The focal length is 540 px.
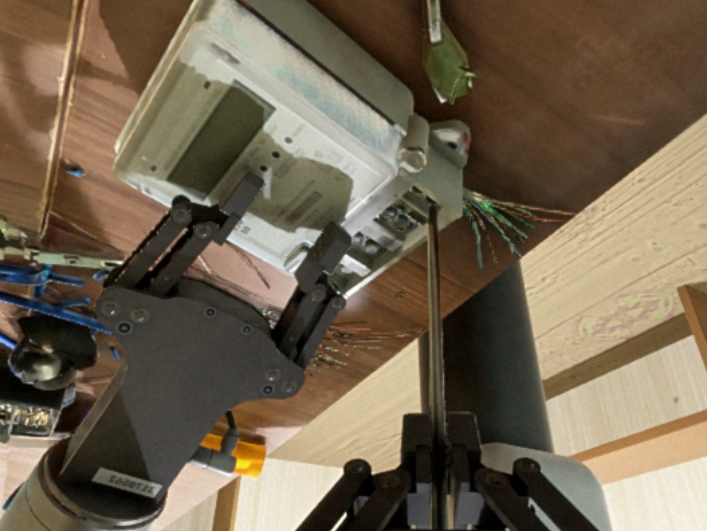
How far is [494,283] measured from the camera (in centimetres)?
56.4

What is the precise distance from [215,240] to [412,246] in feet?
0.301

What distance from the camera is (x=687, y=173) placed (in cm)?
128.3

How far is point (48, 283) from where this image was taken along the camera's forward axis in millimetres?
405

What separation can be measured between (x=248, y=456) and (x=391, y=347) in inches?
9.60

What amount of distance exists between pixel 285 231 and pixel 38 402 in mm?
337

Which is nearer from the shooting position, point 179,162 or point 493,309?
point 179,162

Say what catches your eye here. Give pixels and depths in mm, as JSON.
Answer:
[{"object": "green tag", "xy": [446, 82], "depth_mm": 211}, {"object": "loose wire strands", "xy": [475, 197], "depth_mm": 268}, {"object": "black plastic fitting", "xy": [50, 365], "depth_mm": 431}]

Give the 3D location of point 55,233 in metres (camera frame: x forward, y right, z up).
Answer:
(0.355, -0.183, 0.019)

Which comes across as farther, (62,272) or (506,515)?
(62,272)

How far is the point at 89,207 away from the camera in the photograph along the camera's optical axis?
33.8 cm

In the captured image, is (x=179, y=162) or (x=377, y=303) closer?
(x=179, y=162)

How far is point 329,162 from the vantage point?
0.222m

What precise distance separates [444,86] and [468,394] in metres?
0.350

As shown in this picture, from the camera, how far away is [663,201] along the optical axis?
136.8cm

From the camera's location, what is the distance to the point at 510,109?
0.809ft

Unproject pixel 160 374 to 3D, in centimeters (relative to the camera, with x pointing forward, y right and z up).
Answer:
(22.6, -7.8, -4.5)

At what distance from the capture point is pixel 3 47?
0.801ft
